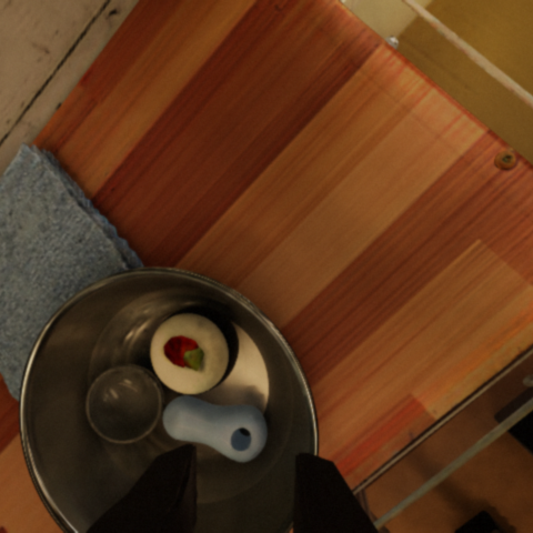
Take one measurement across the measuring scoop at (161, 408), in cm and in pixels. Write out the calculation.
Actual size ≈ 8.5 cm
Opposite edges: (86, 397), (266, 425)
Size in pixels = sqrt((266 - 86)^2 + (425 - 397)^2) = 182 px
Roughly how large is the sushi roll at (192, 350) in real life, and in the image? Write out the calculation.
Actual size ≈ 3.7 cm
Opposite edges: (162, 381), (226, 317)
Size in pixels = sqrt((226 - 162)^2 + (381 - 317)^2) = 91 px
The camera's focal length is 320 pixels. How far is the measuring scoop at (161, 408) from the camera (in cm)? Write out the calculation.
Depth = focal length * actual size / size in pixels = 320 * 8.5 / 182 = 14.9 cm
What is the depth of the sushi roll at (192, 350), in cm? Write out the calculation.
Depth = focal length * actual size / size in pixels = 320 * 3.7 / 91 = 13.0 cm
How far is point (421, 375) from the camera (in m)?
0.143
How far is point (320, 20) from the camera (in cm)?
14.8
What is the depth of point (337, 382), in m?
0.150
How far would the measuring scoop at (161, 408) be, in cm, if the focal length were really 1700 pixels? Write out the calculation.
Depth = focal length * actual size / size in pixels = 1700 * 8.5 / 182 = 79.4 cm
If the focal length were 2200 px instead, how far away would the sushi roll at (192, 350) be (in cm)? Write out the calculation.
Depth = focal length * actual size / size in pixels = 2200 * 3.7 / 91 = 89.5 cm
